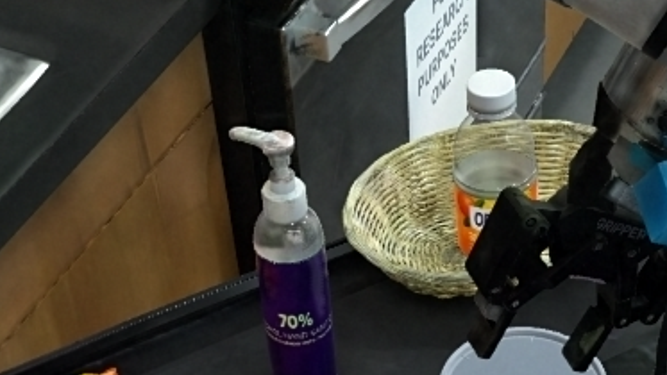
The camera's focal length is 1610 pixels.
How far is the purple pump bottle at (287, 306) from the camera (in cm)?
105.7
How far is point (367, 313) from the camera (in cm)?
118.5
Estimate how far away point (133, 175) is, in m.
1.454
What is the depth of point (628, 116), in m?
0.856
